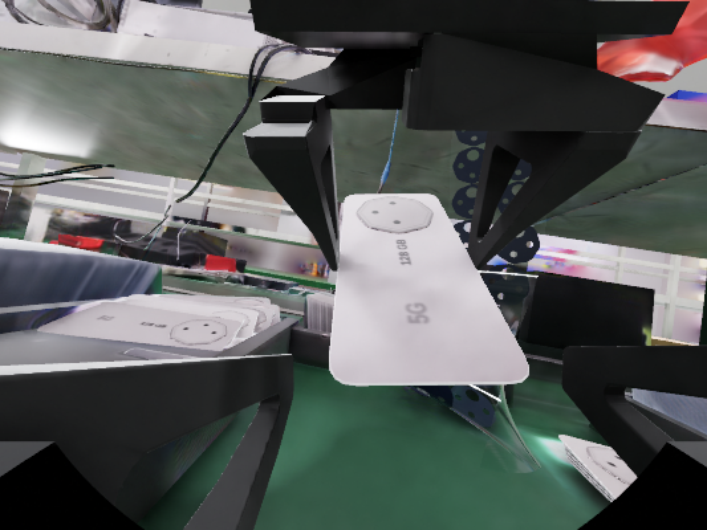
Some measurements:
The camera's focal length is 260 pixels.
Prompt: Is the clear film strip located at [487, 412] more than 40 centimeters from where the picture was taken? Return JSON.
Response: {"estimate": false}

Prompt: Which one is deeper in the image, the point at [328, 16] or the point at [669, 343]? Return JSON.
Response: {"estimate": "point at [669, 343]"}

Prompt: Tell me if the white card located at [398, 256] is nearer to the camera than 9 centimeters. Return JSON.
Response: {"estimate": false}

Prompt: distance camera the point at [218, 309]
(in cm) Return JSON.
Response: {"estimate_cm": 36.8}

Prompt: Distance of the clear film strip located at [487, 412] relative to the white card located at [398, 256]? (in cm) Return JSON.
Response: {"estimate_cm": 16.0}

